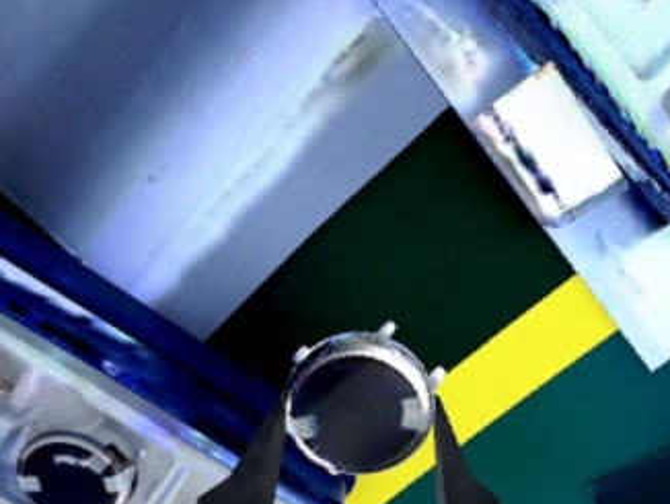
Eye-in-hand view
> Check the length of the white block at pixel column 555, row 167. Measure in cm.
5.8 cm.
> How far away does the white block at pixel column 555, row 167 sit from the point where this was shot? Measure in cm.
15.7 cm.
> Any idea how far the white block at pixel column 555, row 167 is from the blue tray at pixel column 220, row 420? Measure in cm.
17.1 cm.
